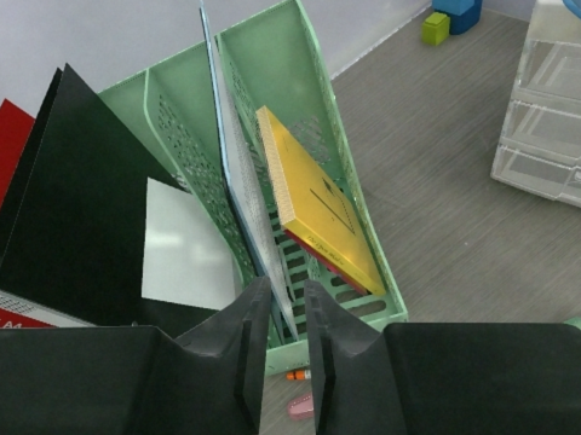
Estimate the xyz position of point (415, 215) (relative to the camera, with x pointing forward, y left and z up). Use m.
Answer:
(0.479, -0.169, 0.000)

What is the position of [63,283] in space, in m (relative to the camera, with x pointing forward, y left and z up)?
(0.221, 0.152, -0.045)

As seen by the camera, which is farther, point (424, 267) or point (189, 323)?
point (424, 267)

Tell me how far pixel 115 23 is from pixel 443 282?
0.55 m

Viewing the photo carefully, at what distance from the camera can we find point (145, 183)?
14.71 inches

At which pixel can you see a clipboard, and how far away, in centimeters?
(258, 249), 22.1 centimeters

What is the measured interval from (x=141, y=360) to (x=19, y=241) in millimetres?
225

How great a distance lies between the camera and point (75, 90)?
314mm

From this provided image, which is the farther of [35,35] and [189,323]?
[35,35]

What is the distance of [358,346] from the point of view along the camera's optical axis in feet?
0.23

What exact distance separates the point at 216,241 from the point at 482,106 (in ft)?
1.47

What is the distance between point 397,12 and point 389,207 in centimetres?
47.4

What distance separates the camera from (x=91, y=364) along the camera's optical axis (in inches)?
1.32

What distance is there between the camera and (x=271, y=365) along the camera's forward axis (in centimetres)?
38.4

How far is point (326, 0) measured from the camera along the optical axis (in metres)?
0.64

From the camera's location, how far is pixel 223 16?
55.7 centimetres

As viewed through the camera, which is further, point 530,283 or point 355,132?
point 355,132

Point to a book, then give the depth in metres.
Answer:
(301,186), 0.325 metres

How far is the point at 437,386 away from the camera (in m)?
0.03
